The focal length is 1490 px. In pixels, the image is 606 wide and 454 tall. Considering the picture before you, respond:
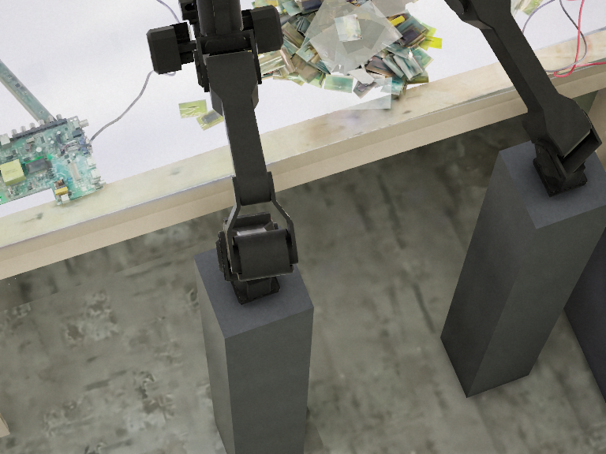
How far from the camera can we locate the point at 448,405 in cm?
306.4

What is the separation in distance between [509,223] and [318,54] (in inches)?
15.96

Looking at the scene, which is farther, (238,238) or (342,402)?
(342,402)

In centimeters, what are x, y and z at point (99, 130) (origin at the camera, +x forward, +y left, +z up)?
(225.8, 30.9, 14.7)

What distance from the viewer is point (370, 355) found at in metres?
3.109

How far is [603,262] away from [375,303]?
0.504 meters

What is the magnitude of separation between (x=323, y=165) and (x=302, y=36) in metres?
0.208

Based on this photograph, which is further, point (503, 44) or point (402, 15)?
point (402, 15)

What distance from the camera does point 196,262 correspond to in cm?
222.0

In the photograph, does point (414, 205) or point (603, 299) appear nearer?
point (603, 299)

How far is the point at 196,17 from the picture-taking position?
202.9cm

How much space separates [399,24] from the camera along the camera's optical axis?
7.757 feet

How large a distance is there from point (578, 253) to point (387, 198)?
85.1cm

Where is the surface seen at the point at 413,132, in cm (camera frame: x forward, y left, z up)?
(238.9, -17.8, 15.3)

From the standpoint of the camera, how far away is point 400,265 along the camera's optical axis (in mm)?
3184

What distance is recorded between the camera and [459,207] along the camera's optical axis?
10.604 ft

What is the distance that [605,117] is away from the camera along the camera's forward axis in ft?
8.893
